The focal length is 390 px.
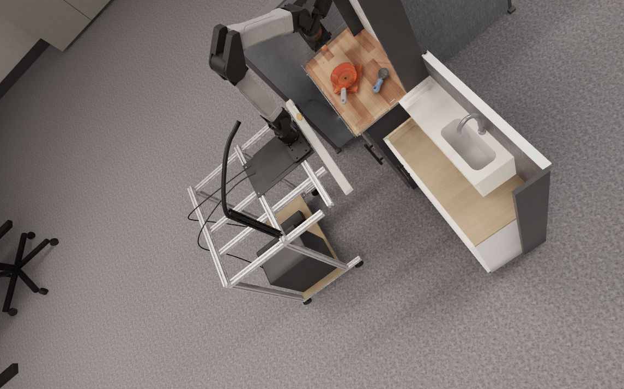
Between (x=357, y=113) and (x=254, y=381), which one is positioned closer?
(x=357, y=113)

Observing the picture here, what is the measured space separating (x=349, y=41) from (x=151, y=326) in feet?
6.14

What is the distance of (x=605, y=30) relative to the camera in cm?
156.0

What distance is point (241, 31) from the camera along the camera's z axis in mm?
1008

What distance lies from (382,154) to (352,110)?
22.2cm

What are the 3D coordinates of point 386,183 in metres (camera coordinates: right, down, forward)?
(0.347, -0.051, 1.813)

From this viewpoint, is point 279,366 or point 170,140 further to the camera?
point 170,140

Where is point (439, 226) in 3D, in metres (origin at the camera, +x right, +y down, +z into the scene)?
(0.535, 0.132, 1.631)

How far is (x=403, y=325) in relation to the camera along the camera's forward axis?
1.57 meters

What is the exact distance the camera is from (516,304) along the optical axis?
4.607 feet

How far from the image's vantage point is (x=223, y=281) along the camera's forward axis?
132.4 centimetres

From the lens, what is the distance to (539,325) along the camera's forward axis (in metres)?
1.35

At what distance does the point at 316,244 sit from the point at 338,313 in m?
0.34

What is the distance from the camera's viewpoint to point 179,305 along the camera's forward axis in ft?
7.19

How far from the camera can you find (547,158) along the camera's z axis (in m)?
1.51

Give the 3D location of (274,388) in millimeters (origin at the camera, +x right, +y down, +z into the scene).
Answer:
(-169, 875, 1755)

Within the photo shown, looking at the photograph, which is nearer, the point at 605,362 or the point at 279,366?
the point at 605,362

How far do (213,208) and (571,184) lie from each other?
1777 mm

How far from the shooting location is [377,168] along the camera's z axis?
1.86 m

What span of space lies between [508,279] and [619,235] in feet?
1.26

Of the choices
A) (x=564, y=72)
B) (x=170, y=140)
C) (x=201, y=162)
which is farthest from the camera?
(x=170, y=140)

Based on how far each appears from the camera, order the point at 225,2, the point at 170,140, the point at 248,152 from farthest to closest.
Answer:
the point at 225,2
the point at 170,140
the point at 248,152

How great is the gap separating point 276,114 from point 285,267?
0.61 m
